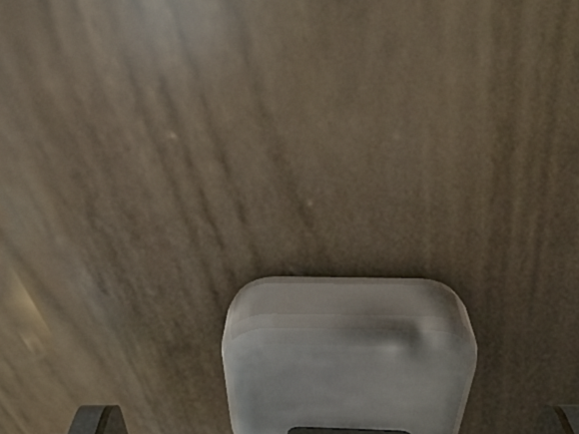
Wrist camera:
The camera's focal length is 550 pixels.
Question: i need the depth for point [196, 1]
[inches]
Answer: 3.5 in

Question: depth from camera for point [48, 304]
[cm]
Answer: 13.1 cm

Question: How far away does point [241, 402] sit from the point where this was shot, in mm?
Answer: 115 mm

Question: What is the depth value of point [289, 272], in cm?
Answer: 12.2 cm

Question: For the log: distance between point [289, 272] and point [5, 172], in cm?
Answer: 6.1 cm

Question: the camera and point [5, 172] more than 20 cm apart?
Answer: No

